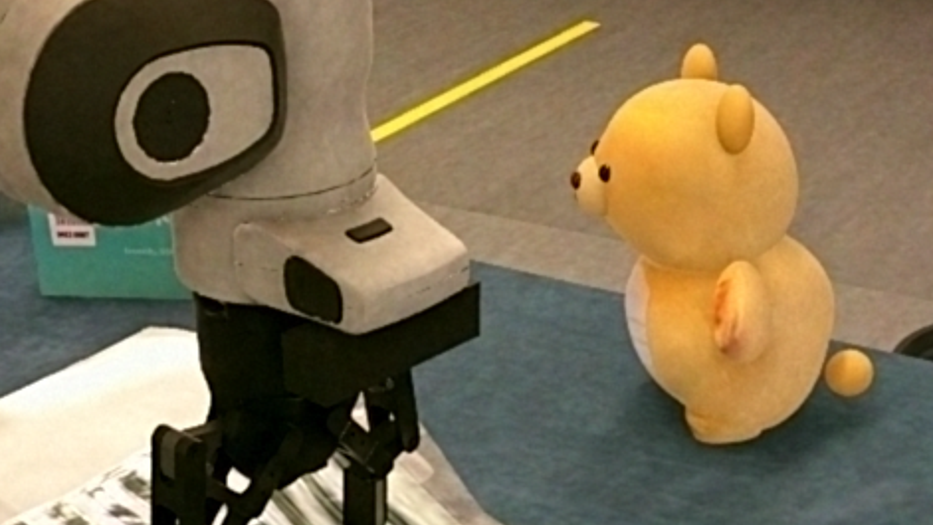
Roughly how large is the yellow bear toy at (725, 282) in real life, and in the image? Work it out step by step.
True size ≈ 19.8 cm
Endpoints: (649, 87), (780, 421)
Apparent size = √((780 - 649)² + (421 - 87)²) = 359 px
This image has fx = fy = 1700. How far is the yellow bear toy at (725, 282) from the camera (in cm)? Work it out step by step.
Depth = focal length × true size / apparent size = 1700 × 19.8 / 359 = 93.8 cm
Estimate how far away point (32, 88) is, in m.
0.583
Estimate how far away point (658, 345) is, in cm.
94.2
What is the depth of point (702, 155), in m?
0.898
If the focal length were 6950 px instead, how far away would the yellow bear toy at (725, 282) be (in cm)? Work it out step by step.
Depth = focal length × true size / apparent size = 6950 × 19.8 / 359 = 383.3 cm
